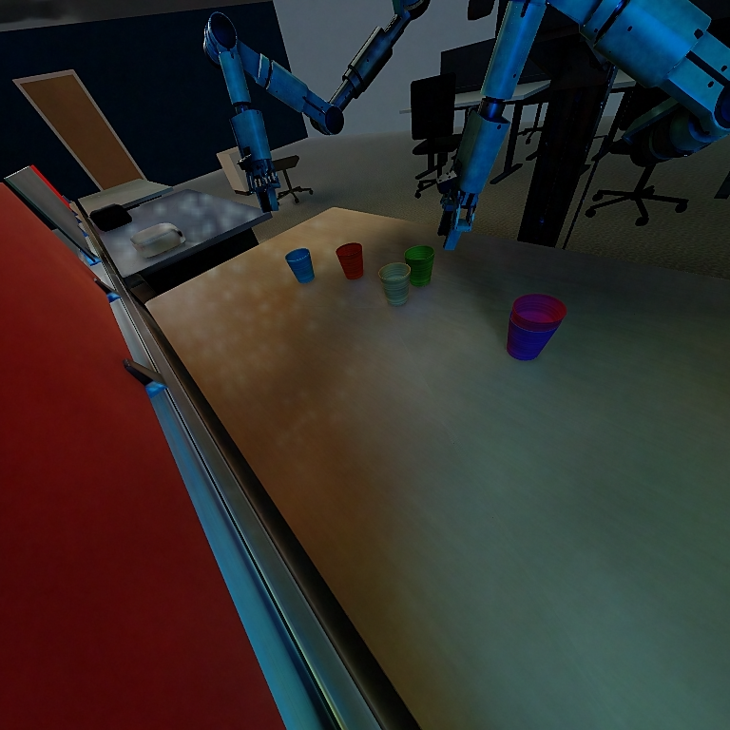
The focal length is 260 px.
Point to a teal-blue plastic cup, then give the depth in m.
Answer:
(302,275), 0.814 m

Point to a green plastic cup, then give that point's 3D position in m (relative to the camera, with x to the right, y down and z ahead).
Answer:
(425, 259), at (0.148, -0.258, 0.648)

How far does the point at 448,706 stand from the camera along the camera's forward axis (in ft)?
0.825

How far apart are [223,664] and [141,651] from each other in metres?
0.078

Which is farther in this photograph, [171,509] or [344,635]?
[344,635]

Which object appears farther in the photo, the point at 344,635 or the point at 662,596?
the point at 344,635

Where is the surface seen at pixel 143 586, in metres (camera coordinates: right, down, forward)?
(-0.163, 0.163, 0.193)

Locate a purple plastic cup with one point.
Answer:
(534, 343)

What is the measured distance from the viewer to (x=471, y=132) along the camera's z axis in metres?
0.419

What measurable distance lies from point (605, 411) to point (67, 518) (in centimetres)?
62.1

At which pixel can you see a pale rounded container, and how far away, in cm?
[152,236], 120.4 cm

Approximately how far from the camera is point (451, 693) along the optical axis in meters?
0.256

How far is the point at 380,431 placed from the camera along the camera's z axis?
0.454 metres

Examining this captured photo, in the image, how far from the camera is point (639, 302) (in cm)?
54.0

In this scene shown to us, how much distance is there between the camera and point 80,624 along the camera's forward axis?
14.3cm

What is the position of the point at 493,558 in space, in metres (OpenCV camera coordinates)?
(0.155, 0.232, 0.317)

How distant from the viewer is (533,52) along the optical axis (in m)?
0.647

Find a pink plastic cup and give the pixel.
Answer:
(551, 313)

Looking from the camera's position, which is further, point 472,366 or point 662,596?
point 472,366

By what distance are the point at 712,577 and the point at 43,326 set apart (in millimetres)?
828

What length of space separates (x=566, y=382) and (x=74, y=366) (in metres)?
0.727

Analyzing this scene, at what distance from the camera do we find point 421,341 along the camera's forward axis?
0.578 meters

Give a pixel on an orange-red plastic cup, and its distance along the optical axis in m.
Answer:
(346, 252), 0.796 m
